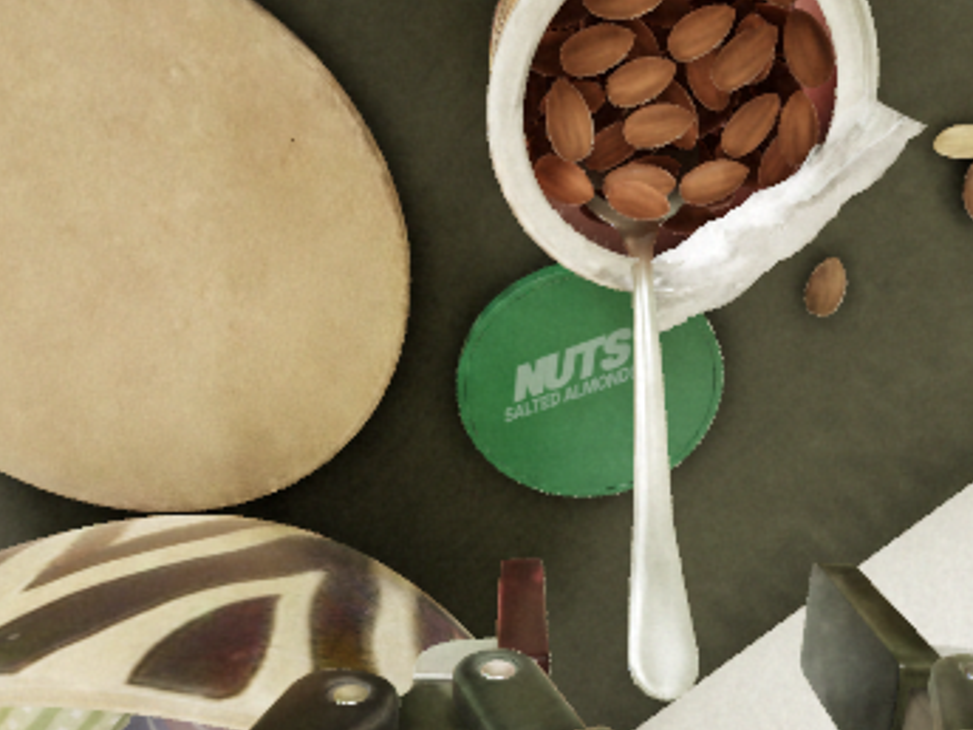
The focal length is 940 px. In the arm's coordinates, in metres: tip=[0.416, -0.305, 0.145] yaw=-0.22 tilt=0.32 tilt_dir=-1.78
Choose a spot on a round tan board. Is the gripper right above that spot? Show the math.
Round tan board: pixel (86, 179)
Going straight down, the gripper lands at: (596, 273)
Gap right in the image ~ -0.148 m
Gap up in the image ~ 0.025 m
Image right, in the arm's axes = (cos(yaw), sin(yaw)) = (cos(-0.22), sin(-0.22)) = (0.976, -0.218)
Image up, in the arm's axes = (-sin(yaw), cos(yaw)) = (0.218, 0.976)
Move = gap right * image right + gap up * image up = -0.148 * (0.976, -0.218) + 0.025 * (0.218, 0.976) = (-0.139, 0.057) m
Goal = tip + move = (0.416, -0.305) + (-0.139, 0.057) = (0.277, -0.248) m
Length of the move = sqrt((-0.139)**2 + 0.057**2) = 0.150 m
Lined up (within 0.02 m)? 0.150 >= 0.02, so no
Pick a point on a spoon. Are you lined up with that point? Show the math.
Spoon: pixel (657, 575)
Going straight down, the gripper lands at: (596, 273)
Gap right in the image ~ 0.006 m
Gap up in the image ~ -0.023 m
Image right, in the arm's axes = (cos(yaw), sin(yaw)) = (cos(-0.22), sin(-0.22)) = (0.976, -0.218)
Image up, in the arm's axes = (-sin(yaw), cos(yaw)) = (0.218, 0.976)
Move = gap right * image right + gap up * image up = 0.006 * (0.976, -0.218) + (-0.023) * (0.218, 0.976) = (0.001, -0.024) m
Goal = tip + move = (0.416, -0.305) + (0.001, -0.024) = (0.417, -0.329) m
Length of the move = sqrt(0.001**2 + (-0.024)**2) = 0.024 m
Lined up (within 0.02 m)? 0.024 >= 0.02, so no
